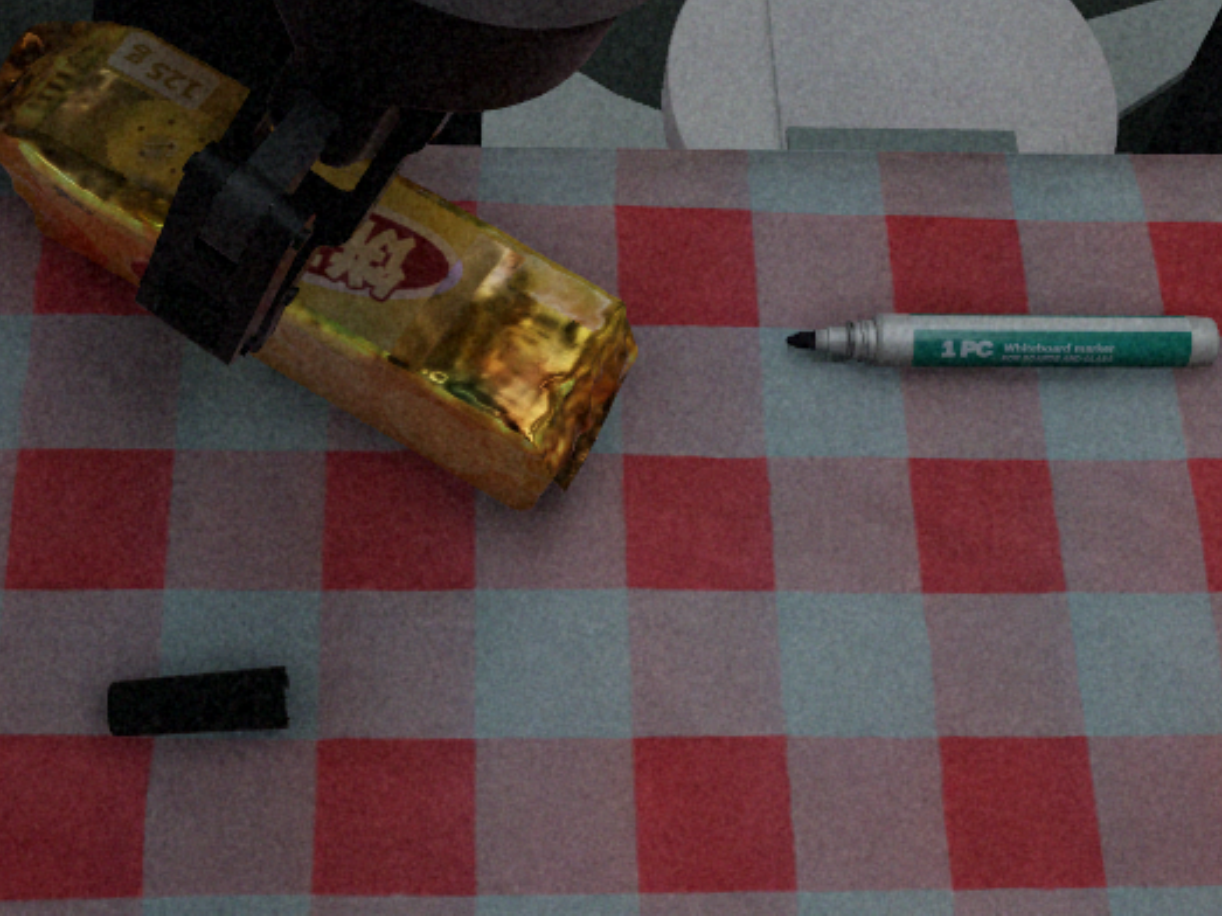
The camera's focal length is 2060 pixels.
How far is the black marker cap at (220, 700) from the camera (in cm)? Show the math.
Real size: about 4.3 cm
Endpoints: (107, 706), (284, 697)
Apparent size = sqrt((284 - 107)^2 + (706 - 697)^2) = 177 px
Depth = focal length * real size / apparent size = 2060 * 4.3 / 177 = 50.0 cm
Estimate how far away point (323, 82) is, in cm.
40.3
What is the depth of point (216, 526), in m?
0.55
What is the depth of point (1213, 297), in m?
0.62
